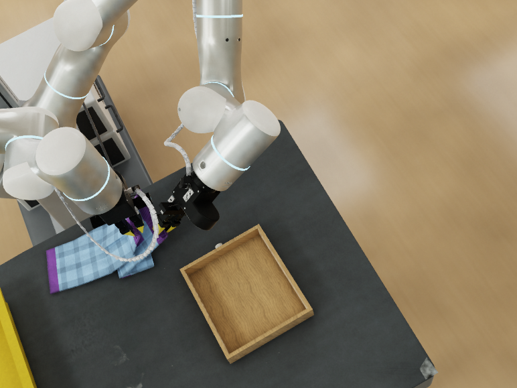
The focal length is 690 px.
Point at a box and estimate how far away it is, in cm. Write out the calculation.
Pixel: (231, 300)
Edges: (217, 244), (272, 338)
Size in the image = sqrt((272 - 217)**2 + (338 - 244)**2) = 109 px
Actual size ~ 25.2 cm
Distance from the camera = focal length * actual size / size in the image = 690 * 25.2 / 109 = 159.5 cm
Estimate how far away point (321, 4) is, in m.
2.910
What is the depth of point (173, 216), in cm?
153.5
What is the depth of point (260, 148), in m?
1.396
